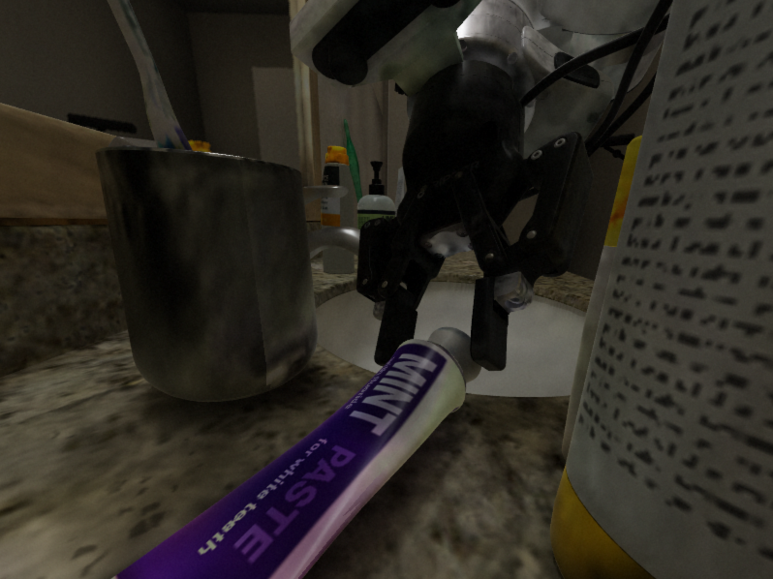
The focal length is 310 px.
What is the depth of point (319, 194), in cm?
33.3
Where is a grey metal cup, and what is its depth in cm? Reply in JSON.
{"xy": [253, 332], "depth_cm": 13.8}
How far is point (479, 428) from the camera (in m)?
0.145
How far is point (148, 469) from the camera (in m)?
0.115
